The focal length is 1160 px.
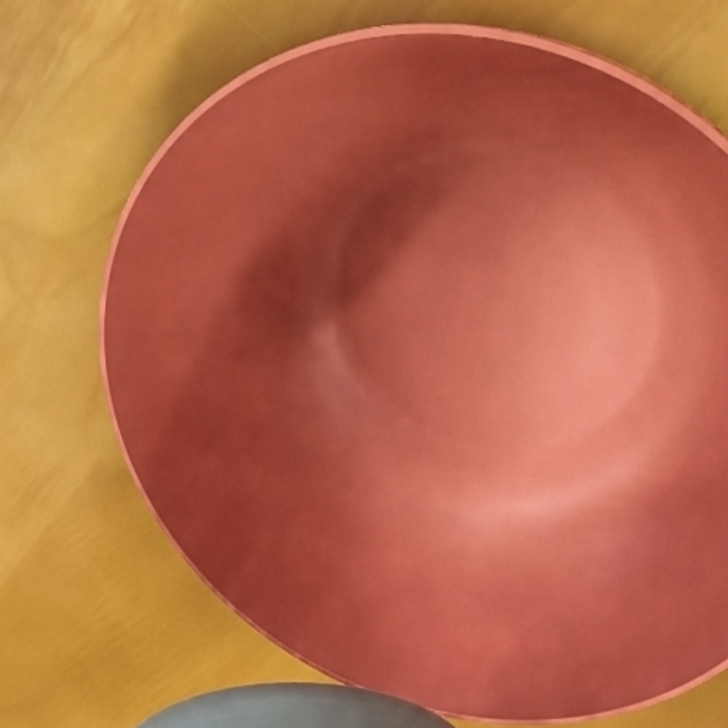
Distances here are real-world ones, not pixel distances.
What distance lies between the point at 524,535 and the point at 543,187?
98 mm

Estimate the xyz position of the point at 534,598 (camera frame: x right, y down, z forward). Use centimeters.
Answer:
(4.5, 6.2, 31.7)

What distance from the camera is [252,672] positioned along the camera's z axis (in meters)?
0.401

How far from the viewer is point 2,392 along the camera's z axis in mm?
384

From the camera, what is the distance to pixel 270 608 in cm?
30.8

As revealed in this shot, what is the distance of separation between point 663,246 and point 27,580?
0.842ft

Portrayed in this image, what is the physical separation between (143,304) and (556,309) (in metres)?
0.108

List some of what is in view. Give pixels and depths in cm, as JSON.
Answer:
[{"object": "pinkish-red bowl", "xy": [494, 312], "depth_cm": 31.4}]

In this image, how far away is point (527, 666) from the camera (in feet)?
0.989

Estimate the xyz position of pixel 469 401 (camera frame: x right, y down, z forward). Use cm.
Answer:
(2.9, 1.0, 32.8)

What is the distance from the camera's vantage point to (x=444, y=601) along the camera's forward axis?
1.055 ft

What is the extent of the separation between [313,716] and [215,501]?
0.364 feet

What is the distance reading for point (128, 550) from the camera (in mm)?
396

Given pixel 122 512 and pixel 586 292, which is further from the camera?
pixel 122 512

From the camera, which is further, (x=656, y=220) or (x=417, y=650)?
(x=417, y=650)

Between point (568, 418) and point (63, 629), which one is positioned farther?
point (63, 629)

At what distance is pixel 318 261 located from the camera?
32.2cm

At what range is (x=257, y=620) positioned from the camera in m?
0.303
